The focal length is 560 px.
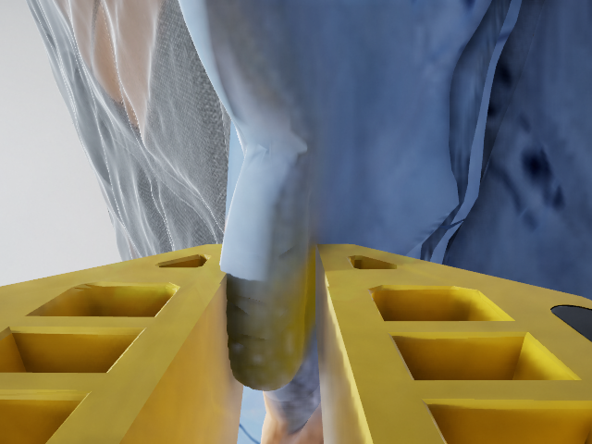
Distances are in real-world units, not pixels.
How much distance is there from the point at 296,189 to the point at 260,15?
0.019 metres

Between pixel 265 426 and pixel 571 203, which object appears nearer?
pixel 265 426

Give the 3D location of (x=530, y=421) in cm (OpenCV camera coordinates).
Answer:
(1.5, 1.3, 3.5)

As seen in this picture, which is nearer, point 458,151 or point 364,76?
point 364,76

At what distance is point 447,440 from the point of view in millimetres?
37

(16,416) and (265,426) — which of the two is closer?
(16,416)

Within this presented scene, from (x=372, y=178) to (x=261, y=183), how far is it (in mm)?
43

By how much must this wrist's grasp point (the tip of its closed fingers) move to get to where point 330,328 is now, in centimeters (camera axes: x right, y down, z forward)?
(0.6, 0.3, -2.7)

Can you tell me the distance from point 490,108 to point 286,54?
0.090 metres

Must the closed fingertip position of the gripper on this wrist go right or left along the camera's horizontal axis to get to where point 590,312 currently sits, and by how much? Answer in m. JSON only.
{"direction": "right", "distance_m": 0.029}

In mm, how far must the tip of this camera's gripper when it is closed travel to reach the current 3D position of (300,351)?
13

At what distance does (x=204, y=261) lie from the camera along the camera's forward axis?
2.80 inches

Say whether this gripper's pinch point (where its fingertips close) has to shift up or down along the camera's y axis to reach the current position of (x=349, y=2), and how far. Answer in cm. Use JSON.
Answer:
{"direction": "up", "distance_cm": 3.9}

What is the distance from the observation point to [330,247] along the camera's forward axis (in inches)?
2.92

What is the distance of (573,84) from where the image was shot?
0.383ft

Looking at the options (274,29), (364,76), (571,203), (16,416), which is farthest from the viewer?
(571,203)

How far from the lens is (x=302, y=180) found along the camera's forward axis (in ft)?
0.211

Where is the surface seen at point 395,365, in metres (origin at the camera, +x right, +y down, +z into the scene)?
(0.007, 0.010, 0.040)

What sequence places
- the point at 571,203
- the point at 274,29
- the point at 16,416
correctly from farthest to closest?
1. the point at 571,203
2. the point at 274,29
3. the point at 16,416

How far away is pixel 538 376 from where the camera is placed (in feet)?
0.141

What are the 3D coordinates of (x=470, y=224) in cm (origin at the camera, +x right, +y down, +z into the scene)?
(4.8, 0.1, 15.3)

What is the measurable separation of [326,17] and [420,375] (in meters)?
0.047

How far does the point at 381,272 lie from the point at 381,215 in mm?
52

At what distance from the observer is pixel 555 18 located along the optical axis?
4.69 inches

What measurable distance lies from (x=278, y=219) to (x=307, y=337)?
2.8cm

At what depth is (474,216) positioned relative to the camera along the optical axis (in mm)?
152

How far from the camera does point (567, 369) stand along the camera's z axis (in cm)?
3.9
